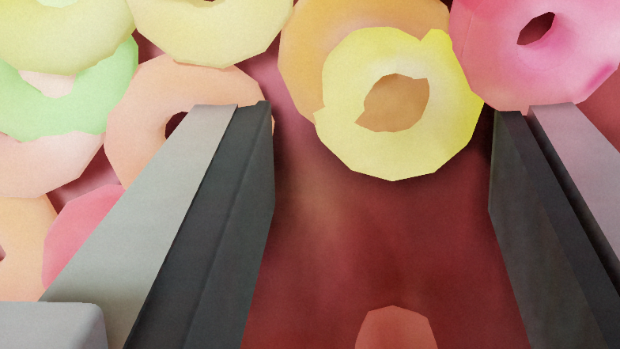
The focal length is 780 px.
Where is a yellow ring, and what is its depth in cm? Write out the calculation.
Pixel: (389, 157)
Edge pixels: (322, 86), (478, 118)
Span in the image = sqrt((478 - 322)^2 + (118 - 86)^2) = 159 px
Real span: about 1.6 cm
Depth = focal length * real span / span in the image = 780 * 1.6 / 159 = 7.8 cm
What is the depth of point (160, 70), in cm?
7.8
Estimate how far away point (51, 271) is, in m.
0.09
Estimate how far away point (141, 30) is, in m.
0.07
